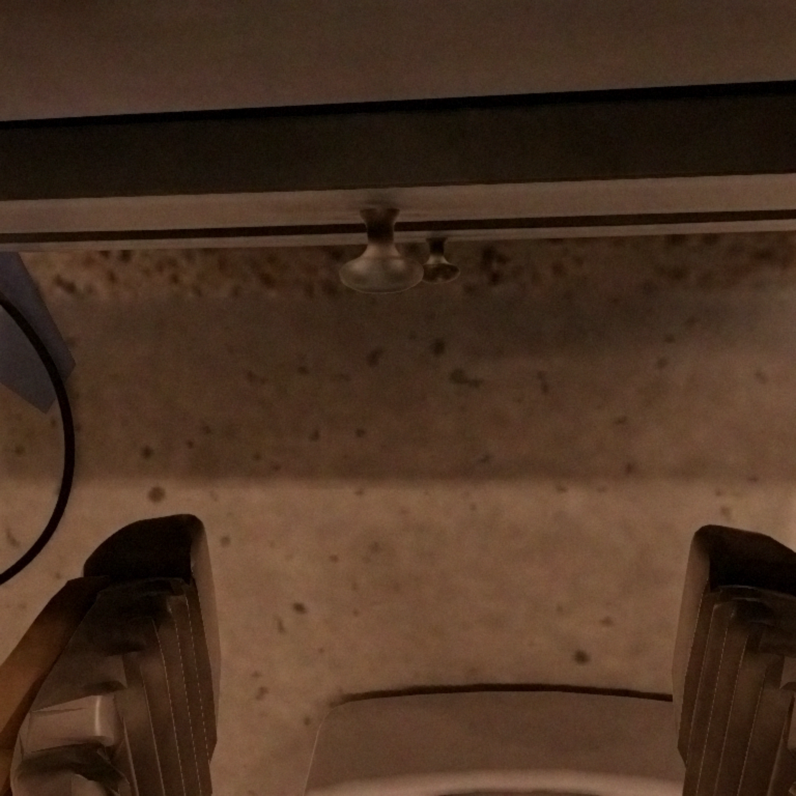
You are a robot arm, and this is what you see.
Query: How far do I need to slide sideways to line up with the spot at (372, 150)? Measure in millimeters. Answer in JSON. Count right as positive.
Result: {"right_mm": -13}
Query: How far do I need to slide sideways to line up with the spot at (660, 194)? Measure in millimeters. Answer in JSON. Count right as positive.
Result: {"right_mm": 72}
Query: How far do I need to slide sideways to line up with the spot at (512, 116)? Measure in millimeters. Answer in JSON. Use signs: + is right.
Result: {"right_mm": 21}
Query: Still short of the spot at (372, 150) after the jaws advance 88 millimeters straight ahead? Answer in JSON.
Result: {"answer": true}
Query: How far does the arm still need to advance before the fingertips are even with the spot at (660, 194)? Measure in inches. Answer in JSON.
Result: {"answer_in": 6.2}
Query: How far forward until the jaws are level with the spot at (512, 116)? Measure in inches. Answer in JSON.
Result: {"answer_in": 4.7}
